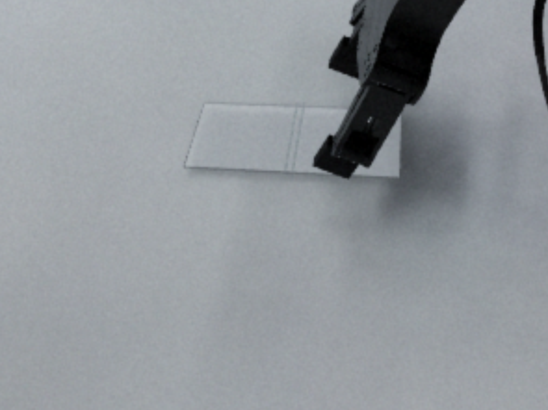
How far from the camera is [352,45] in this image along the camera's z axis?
0.61 metres

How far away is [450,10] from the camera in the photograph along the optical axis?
0.52m

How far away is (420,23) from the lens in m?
0.52

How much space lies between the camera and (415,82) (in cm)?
52.4

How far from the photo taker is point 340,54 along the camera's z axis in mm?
614

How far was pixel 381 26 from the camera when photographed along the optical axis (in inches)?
20.78

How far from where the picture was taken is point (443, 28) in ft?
1.72

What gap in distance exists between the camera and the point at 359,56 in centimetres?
54.8

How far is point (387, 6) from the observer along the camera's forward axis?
0.53m
